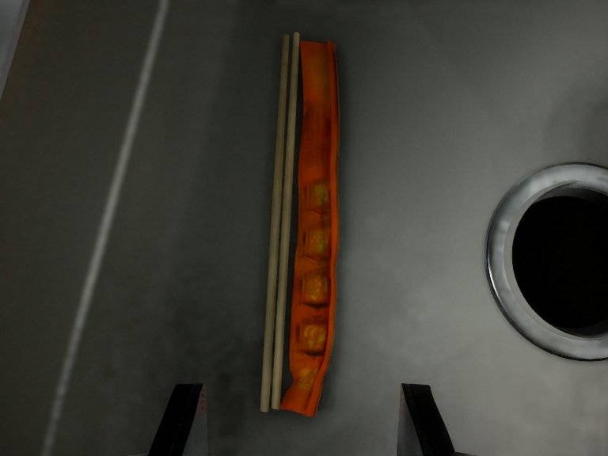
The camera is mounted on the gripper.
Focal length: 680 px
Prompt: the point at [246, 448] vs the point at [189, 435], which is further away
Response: The point at [246, 448]

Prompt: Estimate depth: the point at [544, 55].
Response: 0.418 meters

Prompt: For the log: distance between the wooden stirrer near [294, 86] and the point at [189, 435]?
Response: 0.292 meters

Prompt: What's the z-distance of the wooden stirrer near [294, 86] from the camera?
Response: 0.405 meters

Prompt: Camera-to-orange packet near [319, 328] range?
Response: 0.384 meters

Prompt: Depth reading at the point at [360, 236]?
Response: 0.398 meters

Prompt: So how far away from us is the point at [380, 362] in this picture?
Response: 0.387 meters

